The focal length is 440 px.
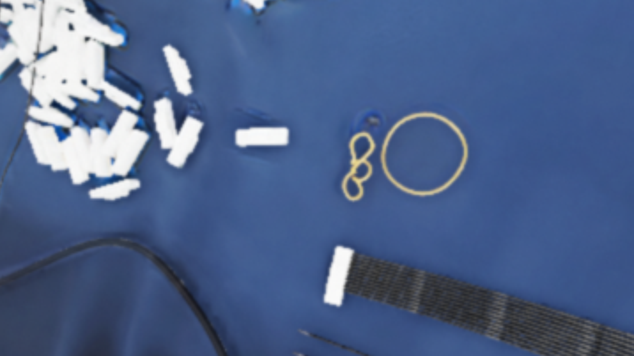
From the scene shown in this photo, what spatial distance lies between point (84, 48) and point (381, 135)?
201 millimetres

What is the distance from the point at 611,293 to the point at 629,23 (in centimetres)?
12.6

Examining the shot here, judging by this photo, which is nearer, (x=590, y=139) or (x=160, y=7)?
(x=590, y=139)

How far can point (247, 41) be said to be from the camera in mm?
270

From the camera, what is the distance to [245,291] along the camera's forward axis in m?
0.247

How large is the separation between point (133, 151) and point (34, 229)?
0.300 ft

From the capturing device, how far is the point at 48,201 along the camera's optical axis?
30.0cm

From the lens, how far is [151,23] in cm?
29.4

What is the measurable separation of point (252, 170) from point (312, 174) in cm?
3.6

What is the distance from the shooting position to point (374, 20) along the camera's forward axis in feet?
0.810

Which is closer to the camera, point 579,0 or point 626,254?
point 626,254

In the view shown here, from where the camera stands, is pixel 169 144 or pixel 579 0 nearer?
pixel 579 0

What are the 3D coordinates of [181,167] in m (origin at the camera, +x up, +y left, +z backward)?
(0.006, 0.079, -0.267)

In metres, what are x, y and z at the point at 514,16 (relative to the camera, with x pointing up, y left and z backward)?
(0.081, -0.099, -0.223)

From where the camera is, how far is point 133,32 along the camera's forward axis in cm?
29.8

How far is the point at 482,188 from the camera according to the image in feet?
0.705

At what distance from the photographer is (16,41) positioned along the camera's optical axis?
316mm
